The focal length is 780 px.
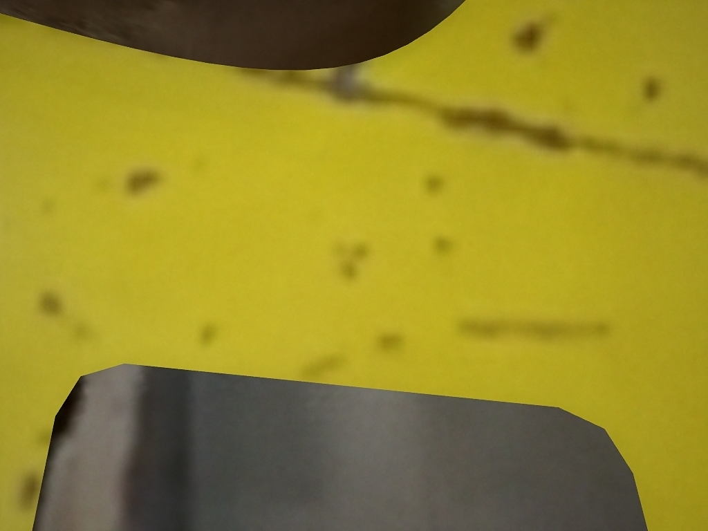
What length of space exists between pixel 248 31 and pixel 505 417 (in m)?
0.070

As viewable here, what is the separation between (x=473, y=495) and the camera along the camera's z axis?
0.253 feet

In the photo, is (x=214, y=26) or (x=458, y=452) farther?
(x=214, y=26)

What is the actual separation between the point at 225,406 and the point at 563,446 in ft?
0.113

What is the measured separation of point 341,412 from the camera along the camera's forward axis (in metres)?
0.079

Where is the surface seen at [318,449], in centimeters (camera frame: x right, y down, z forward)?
(-0.4, 1.9, 7.8)

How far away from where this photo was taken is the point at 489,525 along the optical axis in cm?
7.6

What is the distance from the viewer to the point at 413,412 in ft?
0.259

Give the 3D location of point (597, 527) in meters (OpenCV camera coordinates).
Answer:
(0.024, 0.026, 0.076)

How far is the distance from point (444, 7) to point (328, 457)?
0.291 ft

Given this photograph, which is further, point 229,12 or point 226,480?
point 229,12

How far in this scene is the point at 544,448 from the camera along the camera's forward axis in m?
0.078

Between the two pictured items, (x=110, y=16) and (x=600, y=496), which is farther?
(x=110, y=16)

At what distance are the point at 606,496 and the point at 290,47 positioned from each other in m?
0.081

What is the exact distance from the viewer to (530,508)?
77mm

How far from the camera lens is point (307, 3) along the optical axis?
0.116m

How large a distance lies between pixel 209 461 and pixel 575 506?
0.037 meters

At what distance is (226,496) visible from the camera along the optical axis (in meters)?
0.077

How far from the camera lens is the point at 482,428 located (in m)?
0.079

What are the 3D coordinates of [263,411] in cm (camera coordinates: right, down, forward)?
(-0.9, 1.5, 7.9)
